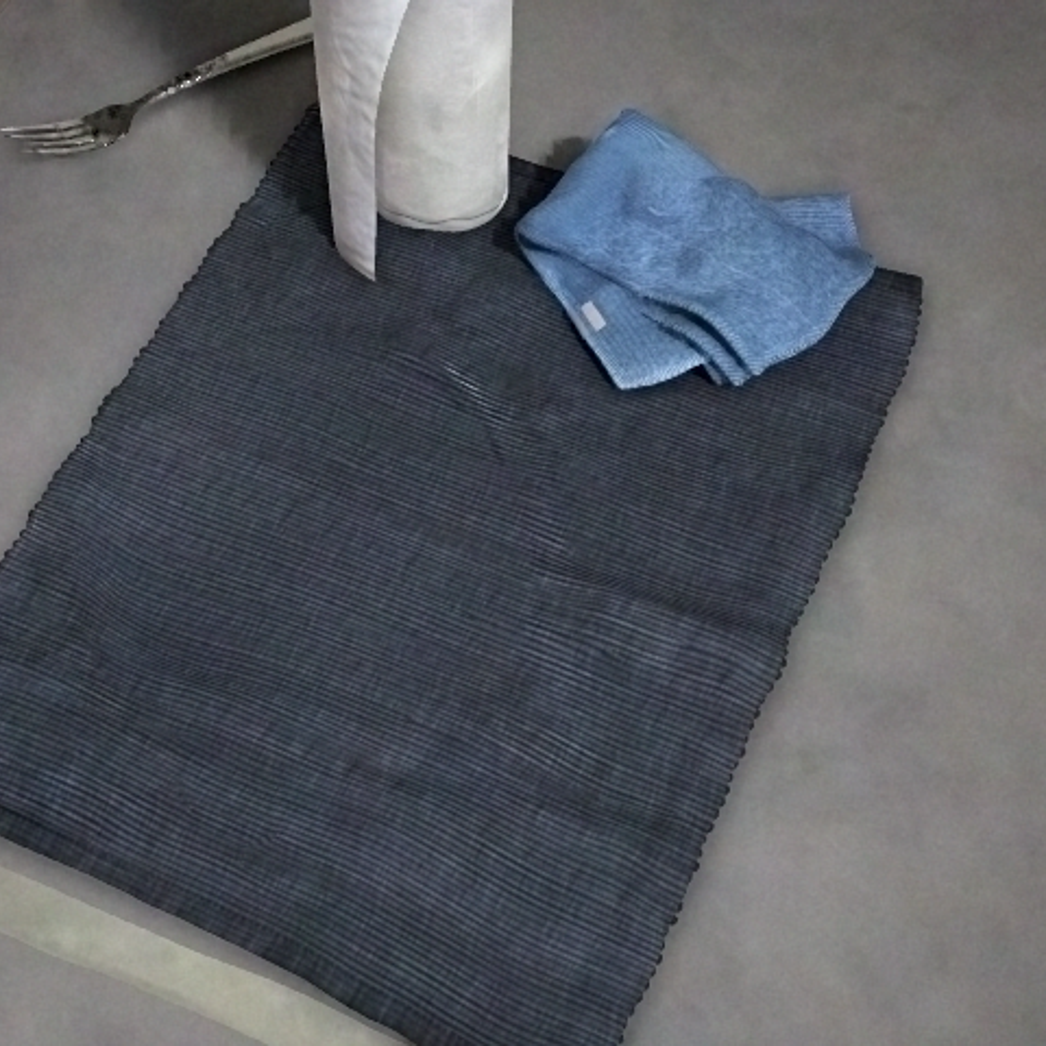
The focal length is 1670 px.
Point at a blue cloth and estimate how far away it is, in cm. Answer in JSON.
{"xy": [641, 295], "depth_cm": 77.9}
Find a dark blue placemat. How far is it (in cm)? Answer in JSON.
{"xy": [277, 534], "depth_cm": 76.1}
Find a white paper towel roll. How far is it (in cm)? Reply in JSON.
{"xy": [406, 112], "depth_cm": 76.2}
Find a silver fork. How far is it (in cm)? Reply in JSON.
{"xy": [114, 120], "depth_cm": 89.6}
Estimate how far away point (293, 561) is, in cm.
75.4
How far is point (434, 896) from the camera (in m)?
0.670
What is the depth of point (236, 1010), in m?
0.661
